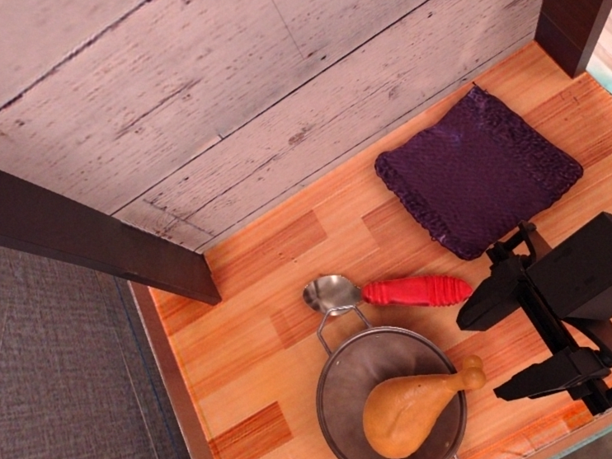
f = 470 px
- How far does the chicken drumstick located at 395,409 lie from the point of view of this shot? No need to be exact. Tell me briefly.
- Maybe 30 cm.
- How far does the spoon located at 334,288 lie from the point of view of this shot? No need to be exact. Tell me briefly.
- Maybe 37 cm.
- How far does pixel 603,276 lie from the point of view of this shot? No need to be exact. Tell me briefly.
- Maybe 20 cm.
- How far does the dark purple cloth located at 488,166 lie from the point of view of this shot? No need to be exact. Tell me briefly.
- Maybe 35 cm.
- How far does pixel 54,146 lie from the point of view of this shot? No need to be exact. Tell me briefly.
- Maybe 24 cm.
